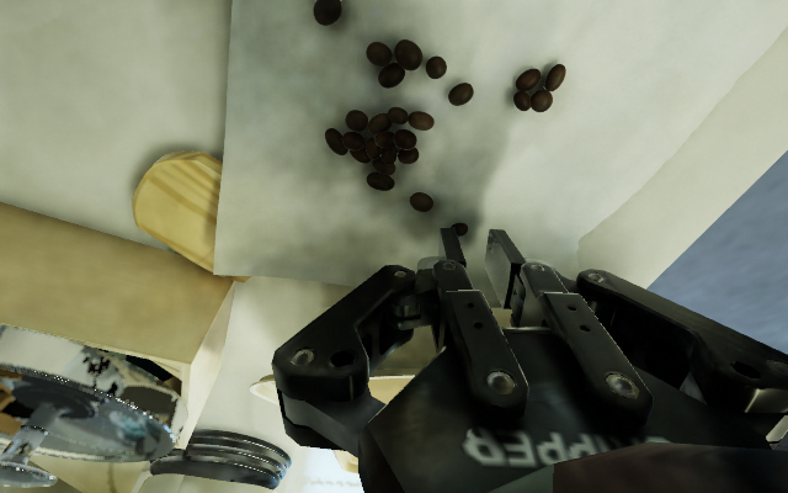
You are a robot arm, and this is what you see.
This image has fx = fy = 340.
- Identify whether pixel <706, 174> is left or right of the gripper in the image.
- right
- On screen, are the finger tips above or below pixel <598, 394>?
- above
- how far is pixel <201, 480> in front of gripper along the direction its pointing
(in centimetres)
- 5.1 cm
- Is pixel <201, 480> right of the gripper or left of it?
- left
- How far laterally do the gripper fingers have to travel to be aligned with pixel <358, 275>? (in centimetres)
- left by 5.8 cm
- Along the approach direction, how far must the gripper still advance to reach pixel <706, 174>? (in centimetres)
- 0.6 cm
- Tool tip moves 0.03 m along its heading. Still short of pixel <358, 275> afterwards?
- no
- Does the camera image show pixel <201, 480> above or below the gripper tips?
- below
